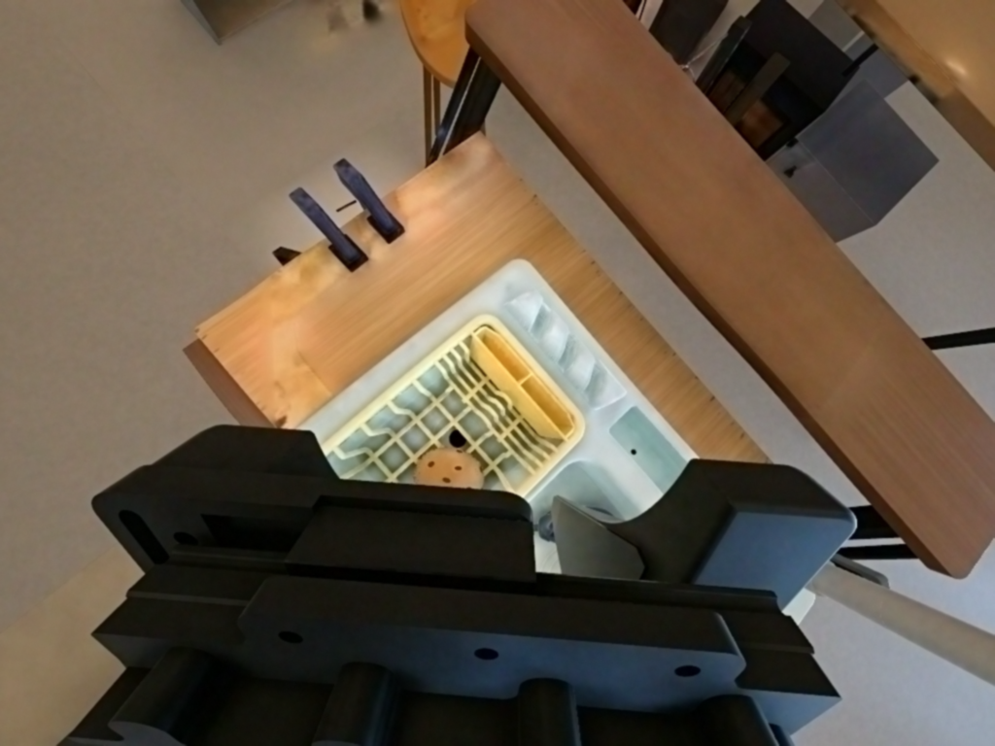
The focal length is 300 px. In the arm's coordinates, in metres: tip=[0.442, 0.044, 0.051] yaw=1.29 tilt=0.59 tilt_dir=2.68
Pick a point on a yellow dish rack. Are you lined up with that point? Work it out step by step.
Yellow dish rack: pixel (487, 353)
Spot straight below the gripper: (482, 457)
Error right in the image ≈ -0.005 m
Error up in the image ≈ 0.089 m
Image right, in the arm's axes = (cos(yaw), sin(yaw)) = (cos(1.29), sin(1.29)) = (0.277, 0.961)
Image up, in the arm's axes = (-sin(yaw), cos(yaw)) = (-0.961, 0.277)
Move = error right × image right + error up × image up = -0.005 × (0.277, 0.961) + 0.089 × (-0.961, 0.277) = (-0.087, 0.020) m
New position = tip + move = (0.442, 0.044) + (-0.087, 0.020) = (0.355, 0.064) m
Distance to move = √((-0.087)² + 0.020²) = 0.089 m
Lined up (within 0.02 m)? 0.089 ≥ 0.02, so no
